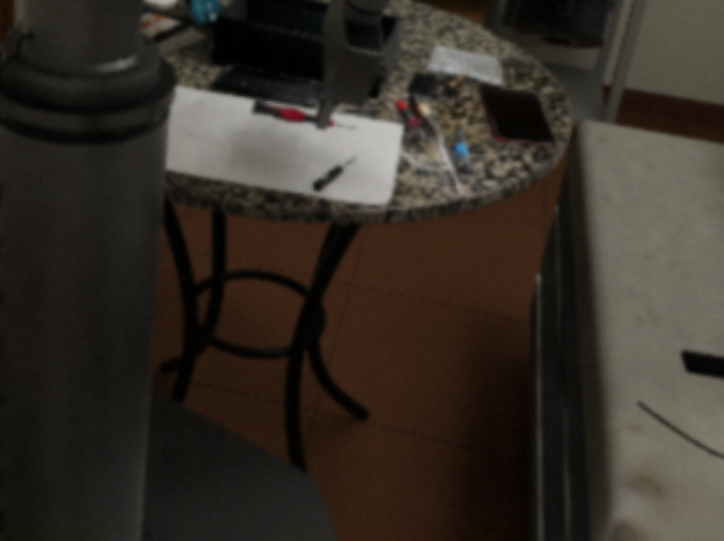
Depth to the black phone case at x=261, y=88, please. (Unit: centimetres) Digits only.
142
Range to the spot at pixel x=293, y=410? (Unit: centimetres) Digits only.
171
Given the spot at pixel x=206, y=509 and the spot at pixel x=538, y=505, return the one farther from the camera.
spot at pixel x=538, y=505
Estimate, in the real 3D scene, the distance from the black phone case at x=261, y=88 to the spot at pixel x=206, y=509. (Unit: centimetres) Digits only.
53
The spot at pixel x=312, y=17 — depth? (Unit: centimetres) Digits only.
154
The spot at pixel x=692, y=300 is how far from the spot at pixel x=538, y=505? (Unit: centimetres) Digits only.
38
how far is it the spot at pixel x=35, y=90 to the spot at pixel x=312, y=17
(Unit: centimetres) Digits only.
75
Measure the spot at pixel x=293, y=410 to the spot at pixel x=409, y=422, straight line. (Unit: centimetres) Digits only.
42
